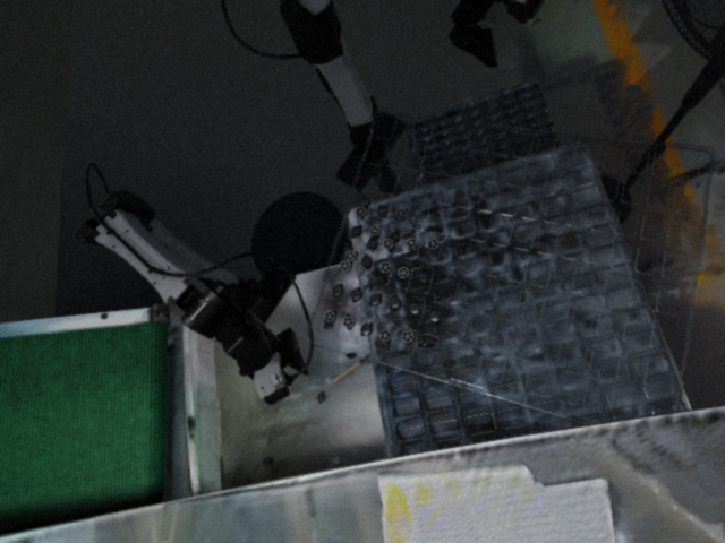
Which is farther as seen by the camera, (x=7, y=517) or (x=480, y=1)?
(x=7, y=517)

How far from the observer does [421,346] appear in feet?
1.988

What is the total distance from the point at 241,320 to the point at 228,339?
0.053m

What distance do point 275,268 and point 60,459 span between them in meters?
0.546

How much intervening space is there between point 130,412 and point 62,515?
0.198 metres

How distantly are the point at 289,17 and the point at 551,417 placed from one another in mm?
689

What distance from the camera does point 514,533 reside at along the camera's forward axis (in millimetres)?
433

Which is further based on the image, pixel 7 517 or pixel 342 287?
pixel 7 517

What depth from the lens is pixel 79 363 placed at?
868 mm

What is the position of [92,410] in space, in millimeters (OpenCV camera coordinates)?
(-521, 269, 843)

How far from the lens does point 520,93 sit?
1.276 meters

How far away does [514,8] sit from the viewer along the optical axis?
56.3cm

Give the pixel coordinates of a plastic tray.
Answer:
(513, 253)

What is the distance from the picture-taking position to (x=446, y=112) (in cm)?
133.5

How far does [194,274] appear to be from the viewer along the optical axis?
0.687m

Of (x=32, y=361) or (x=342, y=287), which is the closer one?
(x=342, y=287)

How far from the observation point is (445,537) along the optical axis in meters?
0.453

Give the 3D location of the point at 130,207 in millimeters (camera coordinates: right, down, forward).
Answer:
(-394, -110, 740)
